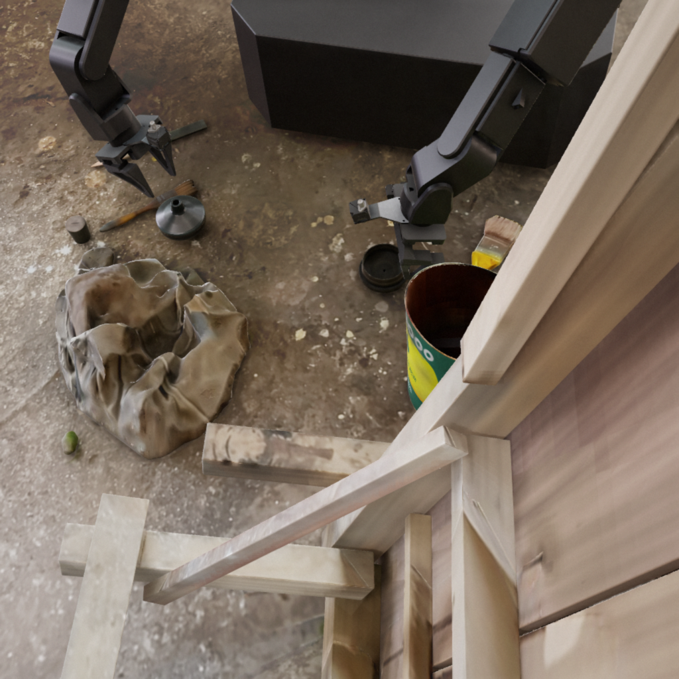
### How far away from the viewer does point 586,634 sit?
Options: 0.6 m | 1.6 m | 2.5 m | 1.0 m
0.6 m

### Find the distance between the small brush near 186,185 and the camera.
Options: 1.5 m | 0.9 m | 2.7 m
1.5 m

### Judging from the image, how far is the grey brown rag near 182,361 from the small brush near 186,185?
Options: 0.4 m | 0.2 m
0.4 m

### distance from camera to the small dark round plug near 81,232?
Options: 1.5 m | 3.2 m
1.5 m

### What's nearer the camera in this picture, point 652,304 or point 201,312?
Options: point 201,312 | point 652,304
point 652,304

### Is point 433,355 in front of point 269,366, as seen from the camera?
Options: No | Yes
Yes

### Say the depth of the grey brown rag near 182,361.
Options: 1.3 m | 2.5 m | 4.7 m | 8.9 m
1.3 m

